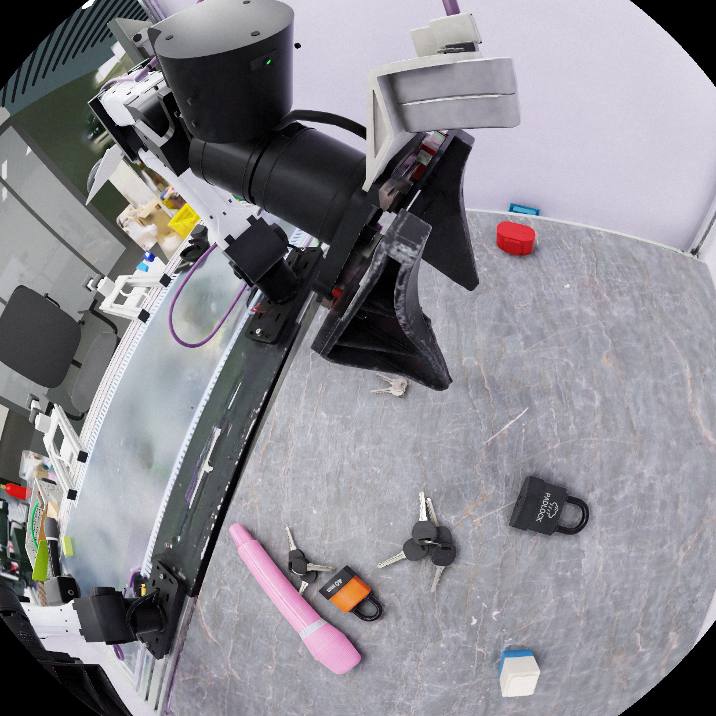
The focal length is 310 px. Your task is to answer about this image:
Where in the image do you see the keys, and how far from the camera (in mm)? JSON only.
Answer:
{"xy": [305, 569], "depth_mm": 300}

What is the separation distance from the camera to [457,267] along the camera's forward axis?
0.221m

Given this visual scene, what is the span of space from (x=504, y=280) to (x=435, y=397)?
204 mm

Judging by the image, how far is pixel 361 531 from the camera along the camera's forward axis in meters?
0.318

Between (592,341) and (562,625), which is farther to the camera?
(592,341)

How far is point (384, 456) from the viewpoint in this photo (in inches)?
13.86

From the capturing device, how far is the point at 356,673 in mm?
228

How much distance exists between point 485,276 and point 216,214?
38.7 centimetres

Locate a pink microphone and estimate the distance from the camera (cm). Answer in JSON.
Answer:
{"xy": [322, 636], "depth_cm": 23.6}

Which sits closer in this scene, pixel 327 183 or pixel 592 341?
pixel 327 183

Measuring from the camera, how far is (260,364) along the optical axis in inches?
18.72

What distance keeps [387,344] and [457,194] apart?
11.0 cm

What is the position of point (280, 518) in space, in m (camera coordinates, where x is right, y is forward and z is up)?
(-0.100, 0.353, -0.209)

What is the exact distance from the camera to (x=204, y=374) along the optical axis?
19.87 inches

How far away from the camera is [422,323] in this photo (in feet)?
0.466

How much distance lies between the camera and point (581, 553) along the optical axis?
0.734 ft

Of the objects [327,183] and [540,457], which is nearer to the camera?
[327,183]

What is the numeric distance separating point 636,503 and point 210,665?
2.061ft

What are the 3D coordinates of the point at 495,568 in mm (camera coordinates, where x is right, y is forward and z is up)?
(147, 253, -227)

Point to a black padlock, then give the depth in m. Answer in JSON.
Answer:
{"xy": [532, 504], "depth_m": 0.248}
